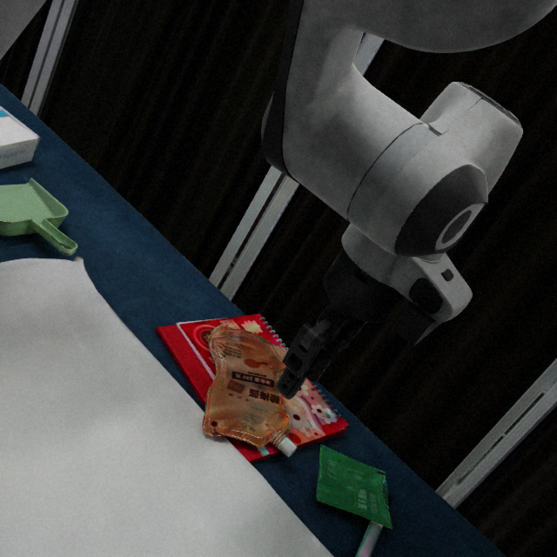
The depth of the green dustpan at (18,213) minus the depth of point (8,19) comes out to 80 cm.
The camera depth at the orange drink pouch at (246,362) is 85 cm.
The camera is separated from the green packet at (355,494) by 78 cm.
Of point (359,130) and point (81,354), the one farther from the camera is point (81,354).
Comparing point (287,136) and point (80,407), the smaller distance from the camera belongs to point (287,136).
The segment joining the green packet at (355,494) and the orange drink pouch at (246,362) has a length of 20 cm.
